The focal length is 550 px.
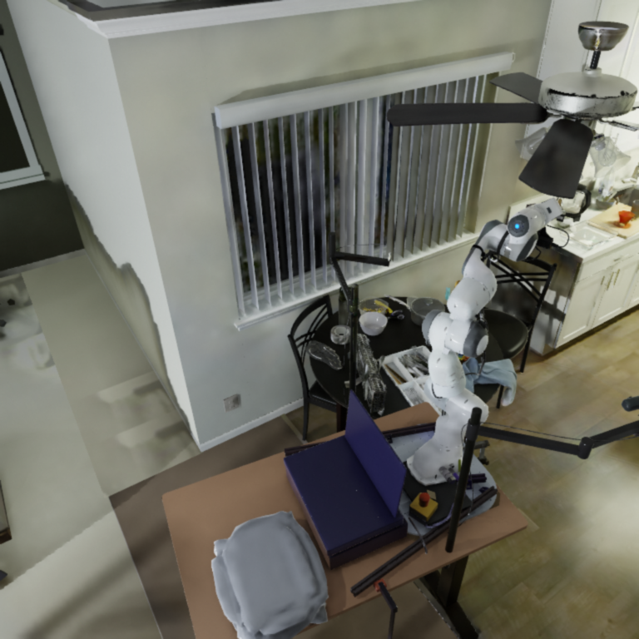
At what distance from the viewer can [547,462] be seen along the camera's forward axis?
334.8 centimetres

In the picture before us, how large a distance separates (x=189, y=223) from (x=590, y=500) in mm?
2660

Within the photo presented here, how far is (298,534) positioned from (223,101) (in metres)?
1.800

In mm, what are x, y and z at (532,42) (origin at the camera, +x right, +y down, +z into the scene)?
(1244, -1618, 3224)

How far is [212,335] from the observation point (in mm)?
3044

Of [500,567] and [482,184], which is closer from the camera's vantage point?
[500,567]

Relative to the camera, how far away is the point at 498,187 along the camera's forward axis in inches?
146.95

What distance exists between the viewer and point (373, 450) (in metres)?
1.951

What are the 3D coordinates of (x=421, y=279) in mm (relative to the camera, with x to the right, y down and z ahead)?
(697, -276, 3782)

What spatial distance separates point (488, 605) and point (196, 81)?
9.019ft

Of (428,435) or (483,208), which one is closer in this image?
(428,435)

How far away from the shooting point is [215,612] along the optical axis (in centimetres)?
177.9

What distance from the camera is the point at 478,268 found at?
1.775 m

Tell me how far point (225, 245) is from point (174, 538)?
4.633 feet

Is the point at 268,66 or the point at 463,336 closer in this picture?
the point at 463,336

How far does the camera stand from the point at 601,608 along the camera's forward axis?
2.655 m

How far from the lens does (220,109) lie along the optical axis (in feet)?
7.774
